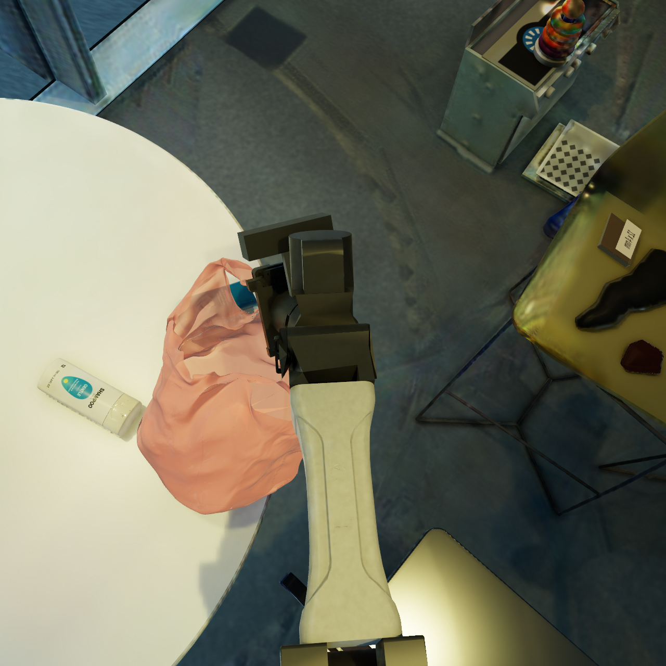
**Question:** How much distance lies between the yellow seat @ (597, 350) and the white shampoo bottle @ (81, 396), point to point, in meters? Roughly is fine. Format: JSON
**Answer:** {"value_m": 0.9}

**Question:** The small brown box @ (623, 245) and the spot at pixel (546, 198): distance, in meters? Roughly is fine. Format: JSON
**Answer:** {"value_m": 1.0}

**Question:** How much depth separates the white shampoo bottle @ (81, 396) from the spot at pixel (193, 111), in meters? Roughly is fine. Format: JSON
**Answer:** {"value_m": 1.5}

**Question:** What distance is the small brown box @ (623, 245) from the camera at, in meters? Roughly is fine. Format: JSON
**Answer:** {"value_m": 1.3}

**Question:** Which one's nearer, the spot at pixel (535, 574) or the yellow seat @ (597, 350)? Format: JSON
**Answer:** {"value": "yellow seat @ (597, 350)"}

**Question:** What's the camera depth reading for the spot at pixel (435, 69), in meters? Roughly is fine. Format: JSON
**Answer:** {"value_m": 2.4}

